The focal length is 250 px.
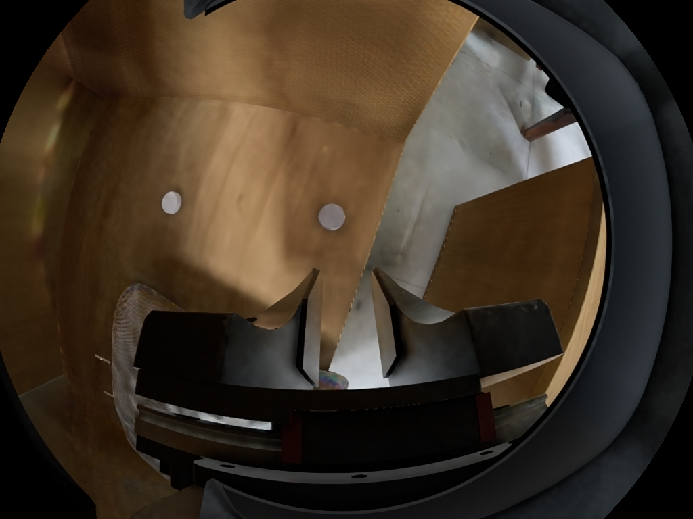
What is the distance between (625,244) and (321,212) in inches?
6.22

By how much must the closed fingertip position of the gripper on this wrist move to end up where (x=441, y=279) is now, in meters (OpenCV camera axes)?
(0.206, 0.039, 0.368)

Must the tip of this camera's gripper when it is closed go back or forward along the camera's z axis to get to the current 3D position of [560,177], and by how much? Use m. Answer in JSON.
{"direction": "forward", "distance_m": 0.073}

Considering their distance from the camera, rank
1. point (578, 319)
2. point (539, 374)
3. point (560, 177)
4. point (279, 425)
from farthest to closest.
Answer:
point (560, 177) → point (539, 374) → point (578, 319) → point (279, 425)

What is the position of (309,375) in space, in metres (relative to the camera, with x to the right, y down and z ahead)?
(-0.015, 0.047, 0.095)

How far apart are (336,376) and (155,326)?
0.147 m

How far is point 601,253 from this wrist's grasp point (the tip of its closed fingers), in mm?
240

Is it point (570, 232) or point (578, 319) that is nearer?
point (578, 319)

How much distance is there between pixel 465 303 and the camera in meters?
0.380

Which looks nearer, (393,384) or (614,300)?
(614,300)

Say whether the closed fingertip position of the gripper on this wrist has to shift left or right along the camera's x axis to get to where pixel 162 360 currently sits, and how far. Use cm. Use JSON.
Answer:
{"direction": "left", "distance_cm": 3.0}

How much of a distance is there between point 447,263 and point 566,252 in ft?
1.052

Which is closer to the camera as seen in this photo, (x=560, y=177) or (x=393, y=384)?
(x=393, y=384)

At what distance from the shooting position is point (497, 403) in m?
0.212

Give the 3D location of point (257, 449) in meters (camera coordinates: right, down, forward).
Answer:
(-0.014, 0.030, 0.030)

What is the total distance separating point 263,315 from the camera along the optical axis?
0.274 feet

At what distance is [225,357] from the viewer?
0.109ft

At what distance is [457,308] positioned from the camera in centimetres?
40.1

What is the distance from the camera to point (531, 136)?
1.804ft

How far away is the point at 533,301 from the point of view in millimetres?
37

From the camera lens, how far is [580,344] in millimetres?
154

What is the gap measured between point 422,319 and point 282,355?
42 millimetres

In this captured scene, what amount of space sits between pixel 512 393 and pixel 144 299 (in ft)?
1.142

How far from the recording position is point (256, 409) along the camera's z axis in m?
0.029

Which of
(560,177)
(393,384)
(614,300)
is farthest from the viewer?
(560,177)

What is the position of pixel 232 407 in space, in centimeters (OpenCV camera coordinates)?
(-1.6, 2.1, 2.9)

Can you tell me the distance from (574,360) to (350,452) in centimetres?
26.0
